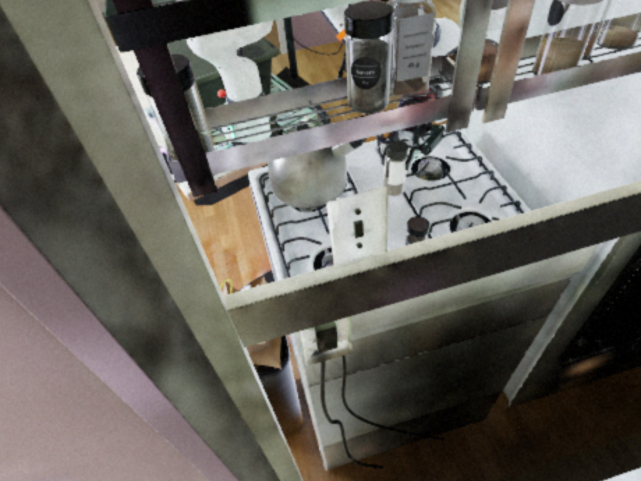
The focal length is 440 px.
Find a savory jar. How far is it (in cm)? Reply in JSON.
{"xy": [369, 39], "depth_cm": 39.6}
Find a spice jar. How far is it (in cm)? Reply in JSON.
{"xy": [188, 73], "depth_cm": 36.2}
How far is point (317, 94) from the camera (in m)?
0.478
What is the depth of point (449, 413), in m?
1.436
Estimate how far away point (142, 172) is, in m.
0.394
